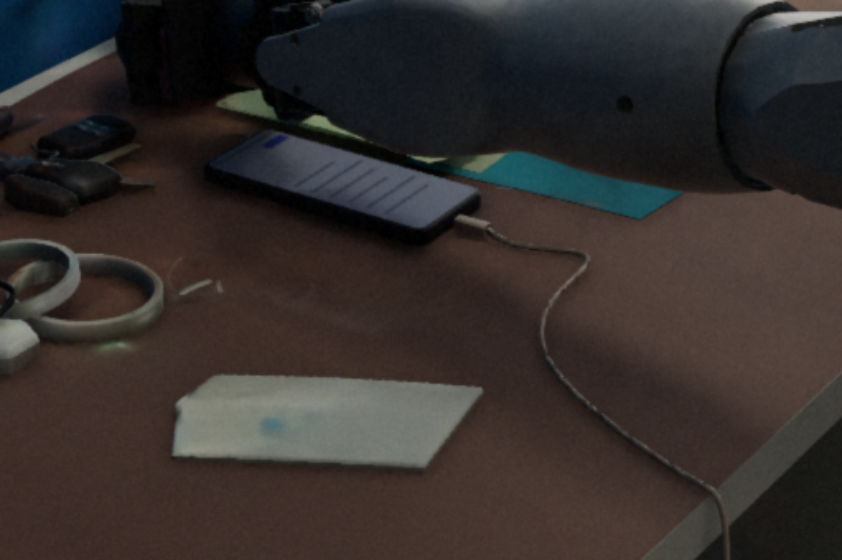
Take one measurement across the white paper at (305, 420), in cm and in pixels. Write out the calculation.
Real size ≈ 14.5 cm
Edge pixels: (176, 415), (456, 428)
Size in the image = √((456 - 176)² + (428 - 415)²) = 280 px
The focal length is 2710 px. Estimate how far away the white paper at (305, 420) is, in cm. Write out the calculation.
Distance = focal length × real size / size in the image = 2710 × 14.5 / 280 = 140.3 cm
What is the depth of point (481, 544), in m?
1.30
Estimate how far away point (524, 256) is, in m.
1.59
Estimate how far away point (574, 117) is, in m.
1.39
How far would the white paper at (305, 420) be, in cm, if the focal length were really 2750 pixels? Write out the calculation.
Distance = focal length × real size / size in the image = 2750 × 14.5 / 280 = 142.4 cm
